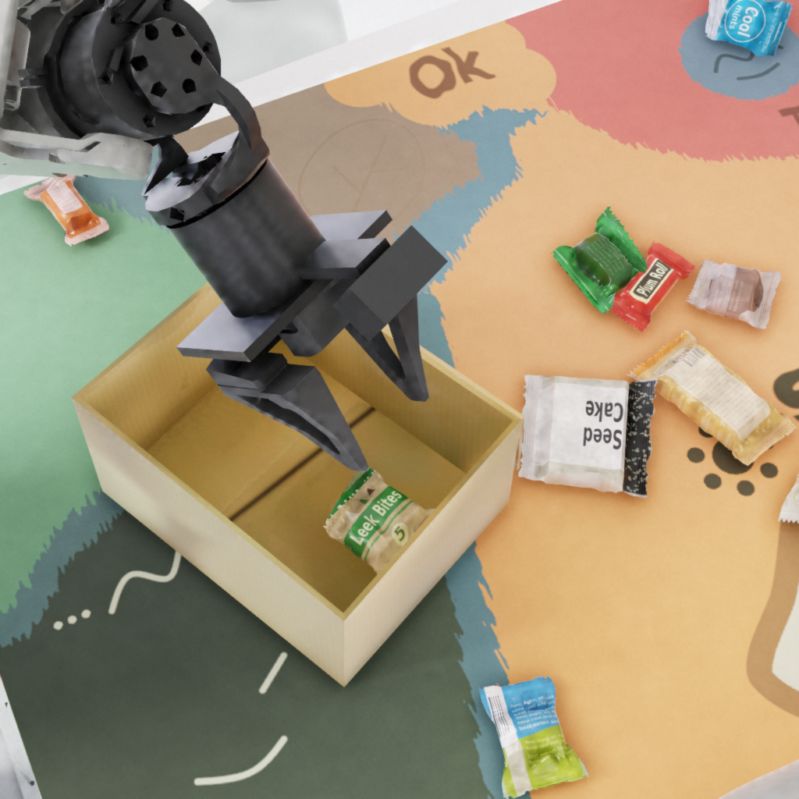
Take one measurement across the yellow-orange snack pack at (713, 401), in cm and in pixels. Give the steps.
Physical size ≈ 8.9 cm
Opposite edges: (657, 352), (768, 448)
Size in the image = sqrt((768 - 657)^2 + (448 - 352)^2) = 147 px
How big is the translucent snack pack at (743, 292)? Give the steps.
Physical size ≈ 5.0 cm
Opposite edges: (696, 279), (772, 301)
Size in the image = sqrt((772 - 696)^2 + (301 - 279)^2) = 79 px
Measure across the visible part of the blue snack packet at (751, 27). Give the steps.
Physical size ≈ 5.5 cm
Opposite edges: (705, 25), (784, 29)
Size in the image = sqrt((784 - 705)^2 + (29 - 25)^2) = 79 px
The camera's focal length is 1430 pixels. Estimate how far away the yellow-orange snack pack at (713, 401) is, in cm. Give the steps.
Distance from the camera = focal length * physical size / size in the image = 1430 * 8.9 / 147 = 86.6 cm
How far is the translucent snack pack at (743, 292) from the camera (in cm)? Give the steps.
Distance from the camera = focal length * physical size / size in the image = 1430 * 5.0 / 79 = 90.5 cm
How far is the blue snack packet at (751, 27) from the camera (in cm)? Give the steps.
Distance from the camera = focal length * physical size / size in the image = 1430 * 5.5 / 79 = 99.6 cm
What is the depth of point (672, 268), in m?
0.916
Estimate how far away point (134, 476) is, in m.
0.778
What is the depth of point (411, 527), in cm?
81.0
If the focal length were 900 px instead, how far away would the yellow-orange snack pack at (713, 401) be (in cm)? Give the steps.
Distance from the camera = focal length * physical size / size in the image = 900 * 8.9 / 147 = 54.5 cm
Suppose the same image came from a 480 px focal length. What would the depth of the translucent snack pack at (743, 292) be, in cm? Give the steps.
Distance from the camera = focal length * physical size / size in the image = 480 * 5.0 / 79 = 30.4 cm
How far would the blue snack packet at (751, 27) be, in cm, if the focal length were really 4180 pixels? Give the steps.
Distance from the camera = focal length * physical size / size in the image = 4180 * 5.5 / 79 = 291.0 cm
